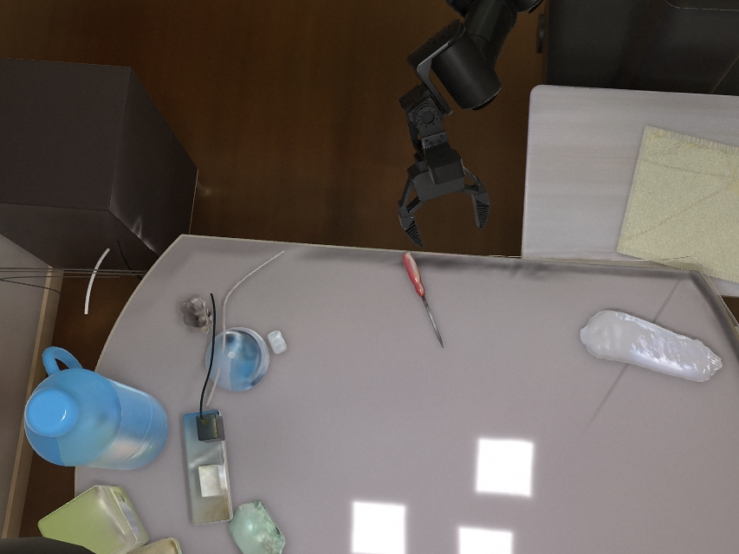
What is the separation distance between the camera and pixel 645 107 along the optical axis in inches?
71.59

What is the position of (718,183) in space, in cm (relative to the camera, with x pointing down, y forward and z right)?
(-17.3, 177.5, 64.1)

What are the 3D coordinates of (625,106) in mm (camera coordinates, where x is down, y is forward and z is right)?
(-322, 1822, 480)

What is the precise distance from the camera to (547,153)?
1.812m

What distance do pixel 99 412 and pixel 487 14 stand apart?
0.850 meters

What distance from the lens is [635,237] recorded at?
69.40 inches

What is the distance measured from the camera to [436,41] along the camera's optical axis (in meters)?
1.454

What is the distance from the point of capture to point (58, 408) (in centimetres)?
130.2

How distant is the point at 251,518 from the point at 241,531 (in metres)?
0.027

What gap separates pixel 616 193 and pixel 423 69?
0.532 meters

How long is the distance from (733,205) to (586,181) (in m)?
0.270

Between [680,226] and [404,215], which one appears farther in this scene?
[680,226]

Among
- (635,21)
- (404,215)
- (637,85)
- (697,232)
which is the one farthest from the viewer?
(635,21)

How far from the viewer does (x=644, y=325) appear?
1.604 m

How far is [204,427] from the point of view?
5.118ft

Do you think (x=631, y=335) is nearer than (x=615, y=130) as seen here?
Yes

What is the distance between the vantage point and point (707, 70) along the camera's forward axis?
1894 mm
